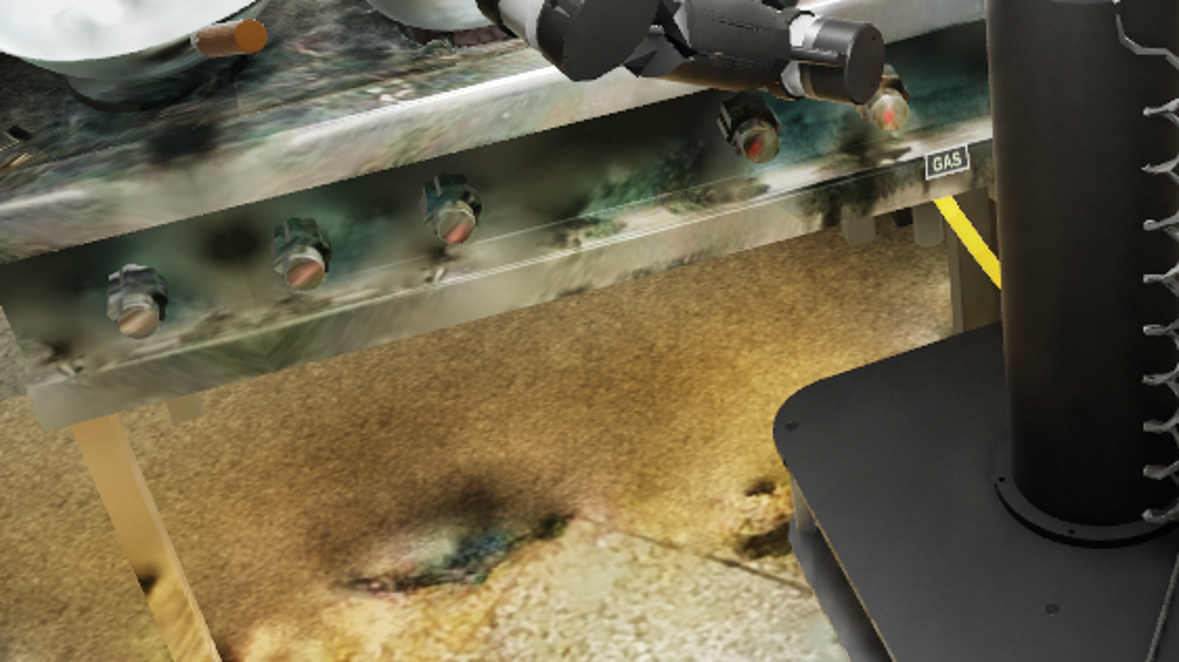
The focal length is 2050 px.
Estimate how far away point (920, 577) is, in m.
1.864
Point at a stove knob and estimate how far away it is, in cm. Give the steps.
Location: (752, 135)
Opposite edges: (734, 96), (770, 161)
Size in pixels = sqrt((770 - 734)^2 + (161 - 96)^2) = 74 px
Real size ≈ 7.7 cm
Distance = focal length * real size / size in pixels = 2050 * 7.7 / 74 = 213.3 cm
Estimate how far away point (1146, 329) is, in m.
1.677
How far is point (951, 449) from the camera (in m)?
1.991
